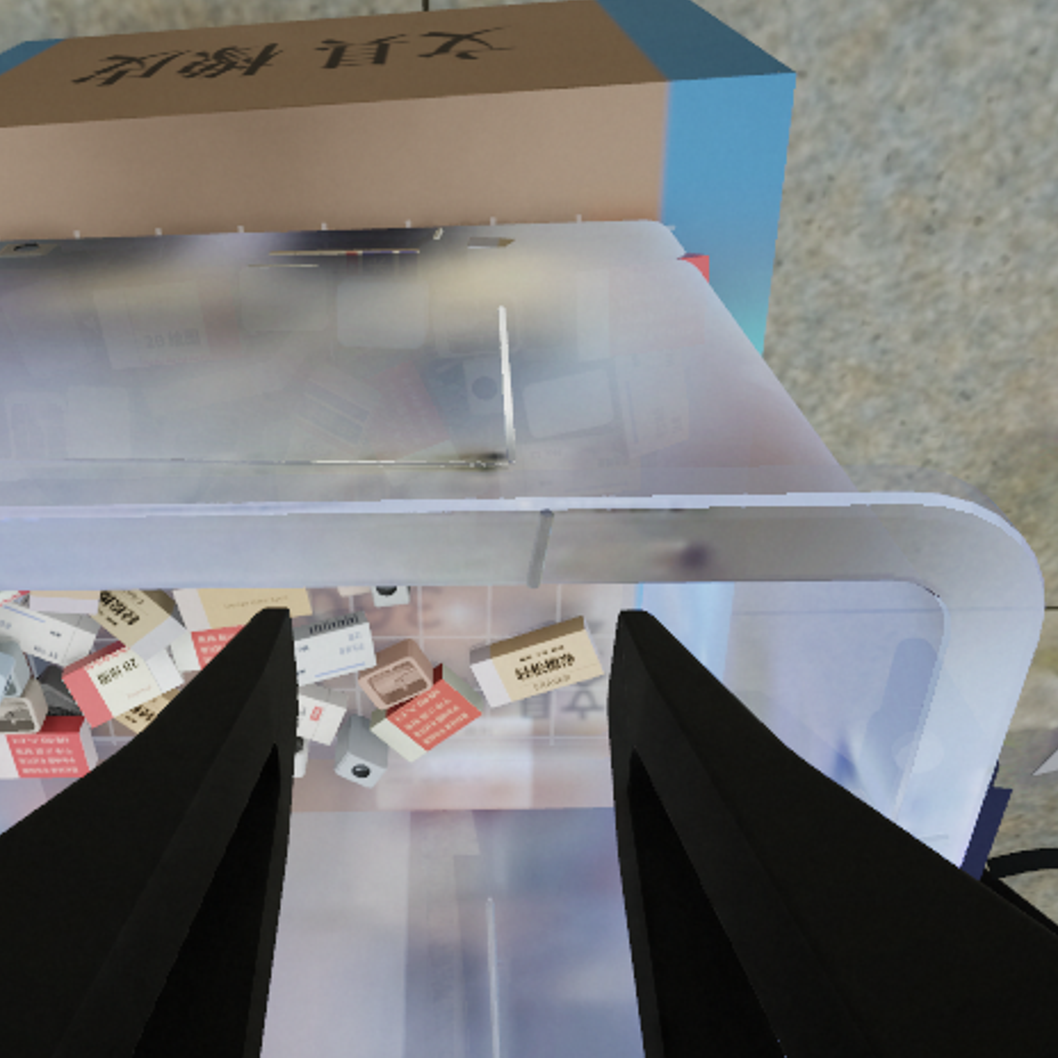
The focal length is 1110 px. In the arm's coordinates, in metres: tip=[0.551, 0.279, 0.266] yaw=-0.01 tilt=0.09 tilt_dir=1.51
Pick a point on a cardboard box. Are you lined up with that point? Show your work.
Cardboard box: pixel (340, 55)
Going straight down, the gripper lands at: (445, 103)
Error right in the image ≈ -0.042 m
Error up in the image ≈ 0.000 m
Image right, in the arm's axes = (cos(yaw), sin(yaw)) = (cos(-0.01), sin(-0.01)) = (1.000, -0.010)
Image up, in the arm's axes = (-sin(yaw), cos(yaw)) = (0.010, 1.000)
Move = error right × image right + error up × image up = -0.042 × (1.000, -0.010) + 0.000 × (0.010, 1.000) = (-0.042, 0.000) m
Goal = tip + move = (0.551, 0.279) + (-0.042, 0.000) = (0.509, 0.279) m
Length of the move = √((-0.042)² + 0.000²) = 0.042 m
Lined up (within 0.02 m)? 0.042 ≥ 0.02, so no
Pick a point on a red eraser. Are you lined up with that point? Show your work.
Red eraser: pixel (30, 755)
Going straight down, the gripper lands at: (445, 103)
Error right in the image ≈ -0.184 m
Error up in the image ≈ -0.265 m
Image right, in the arm's axes = (cos(yaw), sin(yaw)) = (cos(-0.01), sin(-0.01)) = (1.000, -0.010)
Image up, in the arm's axes = (-sin(yaw), cos(yaw)) = (0.010, 1.000)
Move = error right × image right + error up × image up = -0.184 × (1.000, -0.010) + (-0.265) × (0.010, 1.000) = (-0.187, -0.263) m
Goal = tip + move = (0.551, 0.279) + (-0.187, -0.263) = (0.364, 0.016) m
Length of the move = √((-0.187)² + (-0.263)²) = 0.323 m
Lined up (within 0.02 m)? 0.323 ≥ 0.02, so no
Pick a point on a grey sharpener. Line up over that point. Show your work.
Grey sharpener: pixel (359, 749)
Going straight down, the gripper lands at: (445, 103)
Error right in the image ≈ -0.037 m
Error up in the image ≈ -0.261 m
Image right, in the arm's axes = (cos(yaw), sin(yaw)) = (cos(-0.01), sin(-0.01)) = (1.000, -0.010)
Image up, in the arm's axes = (-sin(yaw), cos(yaw)) = (0.010, 1.000)
Move = error right × image right + error up × image up = -0.037 × (1.000, -0.010) + (-0.261) × (0.010, 1.000) = (-0.040, -0.261) m
Goal = tip + move = (0.551, 0.279) + (-0.040, -0.261) = (0.511, 0.018) m
Length of the move = √((-0.040)² + (-0.261)²) = 0.264 m
Lined up already (within 0.02 m)? 0.264 ≥ 0.02, so no
